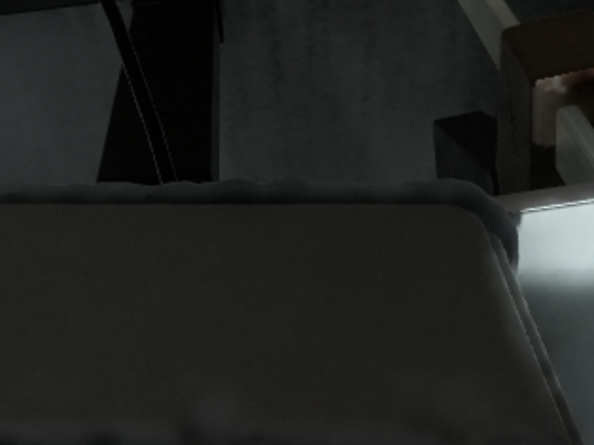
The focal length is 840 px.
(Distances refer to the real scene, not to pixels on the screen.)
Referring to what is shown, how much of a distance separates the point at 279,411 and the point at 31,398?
0.015 m

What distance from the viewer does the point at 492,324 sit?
0.191ft

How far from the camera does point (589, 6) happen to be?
1.095 metres

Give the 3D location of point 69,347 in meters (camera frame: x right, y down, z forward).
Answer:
(-0.015, 0.008, 0.054)

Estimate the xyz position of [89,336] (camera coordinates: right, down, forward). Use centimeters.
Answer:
(-1.4, 0.8, 5.5)

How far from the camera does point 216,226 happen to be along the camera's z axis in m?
0.066

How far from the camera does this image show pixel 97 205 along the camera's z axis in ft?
0.223

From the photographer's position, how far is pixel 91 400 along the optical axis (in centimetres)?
5.0

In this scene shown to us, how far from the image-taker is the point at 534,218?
0.247 feet

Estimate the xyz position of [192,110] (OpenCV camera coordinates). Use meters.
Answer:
(-0.075, -0.078, 0.593)

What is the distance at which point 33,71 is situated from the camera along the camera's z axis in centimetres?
107.0

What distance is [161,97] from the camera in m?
0.614

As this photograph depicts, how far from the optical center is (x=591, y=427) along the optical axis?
0.295 ft
